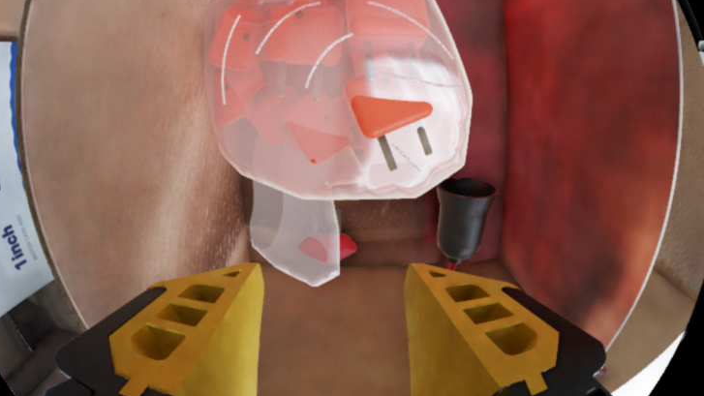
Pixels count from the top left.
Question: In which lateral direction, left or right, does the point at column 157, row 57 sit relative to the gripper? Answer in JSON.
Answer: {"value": "left"}

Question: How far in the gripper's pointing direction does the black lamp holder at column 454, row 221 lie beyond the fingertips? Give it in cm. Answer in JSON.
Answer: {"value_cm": 5.9}

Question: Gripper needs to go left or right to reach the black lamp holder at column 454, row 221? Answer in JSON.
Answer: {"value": "right"}

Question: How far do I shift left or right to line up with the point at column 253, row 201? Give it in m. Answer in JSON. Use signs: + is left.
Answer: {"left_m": 0.059}

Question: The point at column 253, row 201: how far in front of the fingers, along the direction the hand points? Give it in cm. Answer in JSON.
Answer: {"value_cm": 10.0}

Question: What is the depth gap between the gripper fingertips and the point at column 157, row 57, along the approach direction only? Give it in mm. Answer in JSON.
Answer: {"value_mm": 39}

